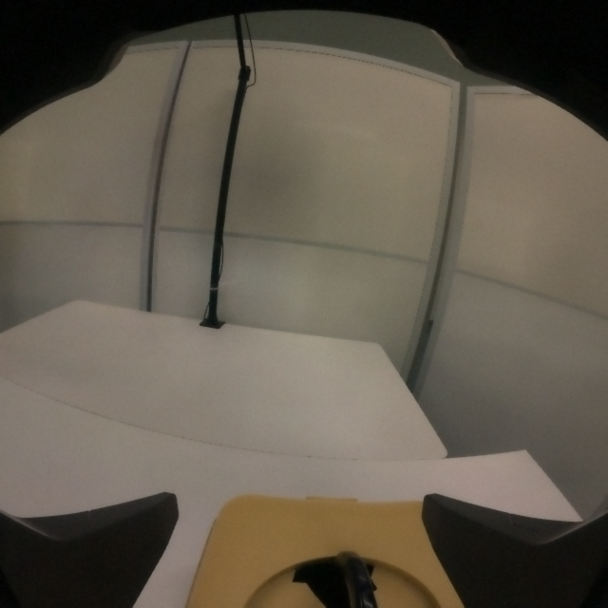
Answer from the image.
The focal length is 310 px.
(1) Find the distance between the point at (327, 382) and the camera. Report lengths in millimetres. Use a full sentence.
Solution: The point at (327, 382) is at a depth of 734 millimetres.
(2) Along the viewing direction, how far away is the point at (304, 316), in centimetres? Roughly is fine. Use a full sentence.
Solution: In this image, the depth of the point at (304, 316) is roughly 106 centimetres.
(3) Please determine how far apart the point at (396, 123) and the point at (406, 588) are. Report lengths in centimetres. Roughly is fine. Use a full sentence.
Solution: Between the point at (396, 123) and the point at (406, 588), the distance is 112 centimetres.
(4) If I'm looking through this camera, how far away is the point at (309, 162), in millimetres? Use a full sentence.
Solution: Along the camera's viewing axis, the point at (309, 162) is 919 millimetres out.
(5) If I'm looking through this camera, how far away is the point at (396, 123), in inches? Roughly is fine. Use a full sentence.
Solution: Relative to the camera, the point at (396, 123) sits at a depth of 35 inches.
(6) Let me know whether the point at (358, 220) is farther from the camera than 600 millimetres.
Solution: yes
